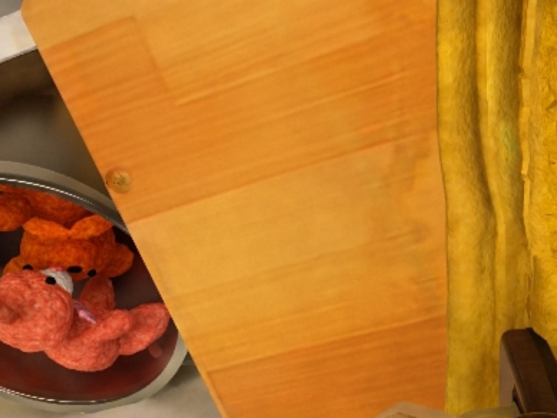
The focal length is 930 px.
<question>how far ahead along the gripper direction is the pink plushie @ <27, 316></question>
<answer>0.191 m.</answer>
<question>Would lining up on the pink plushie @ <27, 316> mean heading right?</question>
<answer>Nope.</answer>
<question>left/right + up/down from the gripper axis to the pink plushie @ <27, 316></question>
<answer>Left by 0.172 m, then down by 0.062 m.</answer>
